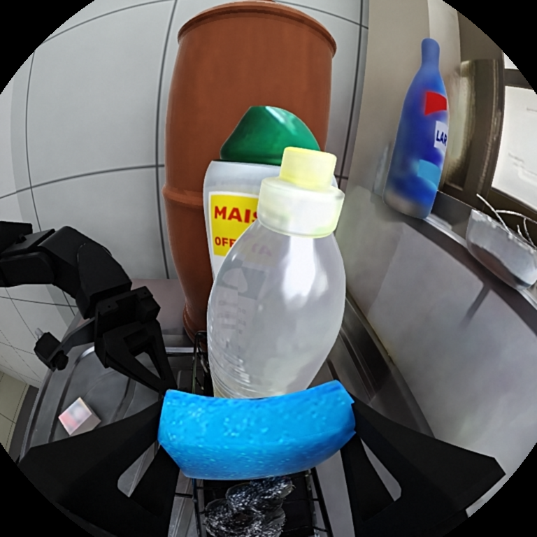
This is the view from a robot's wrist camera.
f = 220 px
Prompt: What is the distance that the fingertips are from the blue cleaner bottle at x=410, y=159?
A) 0.253 metres B) 0.465 metres
Response: A

Prompt: Depth estimate for the white dish at x=481, y=233, please.
A) 0.080 metres B) 0.053 metres C) 0.122 metres
Response: C

Prompt: Test item: indicate whether the small rectangular block at x=73, y=417 is located left or right of the gripper.
A) left B) right
Response: A

Prompt: Which way is the white dish at x=481, y=233, left or right of the gripper jaws?
A) left B) right
Response: B

